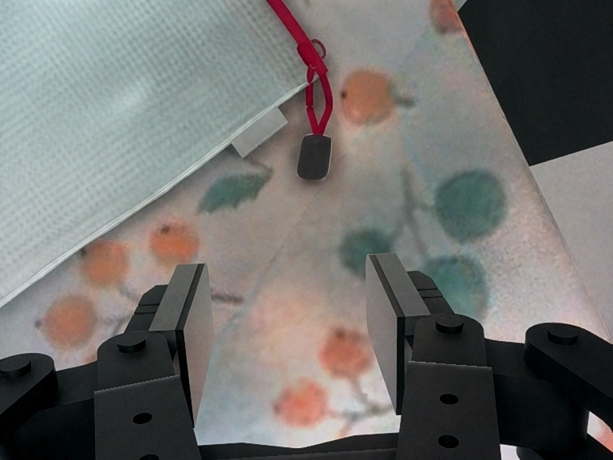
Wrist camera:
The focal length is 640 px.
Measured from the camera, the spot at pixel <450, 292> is 268 mm away.
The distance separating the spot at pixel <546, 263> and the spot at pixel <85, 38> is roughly 212 mm.
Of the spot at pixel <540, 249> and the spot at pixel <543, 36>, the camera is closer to the spot at pixel <540, 249>.
